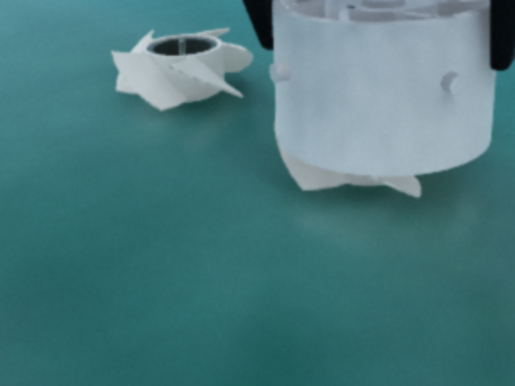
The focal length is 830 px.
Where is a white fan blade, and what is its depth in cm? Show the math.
Position in the image: (201, 66)
Endpoints: (118, 76), (253, 57)
Apparent size = sqrt((253 - 118)^2 + (76 - 57)^2) = 136 px
Actual size: about 4.3 cm
Distance from the camera = focal length * actual size / apparent size = 830 * 4.3 / 136 = 26.2 cm
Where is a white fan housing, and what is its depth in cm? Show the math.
Position in the image: (421, 71)
Endpoints: (270, 75), (496, 75)
Apparent size = 496 - 270 = 226 px
Actual size: about 4.8 cm
Distance from the camera = focal length * actual size / apparent size = 830 * 4.8 / 226 = 17.6 cm
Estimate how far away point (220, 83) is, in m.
0.247
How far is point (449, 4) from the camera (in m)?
0.179
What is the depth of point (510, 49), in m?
0.170
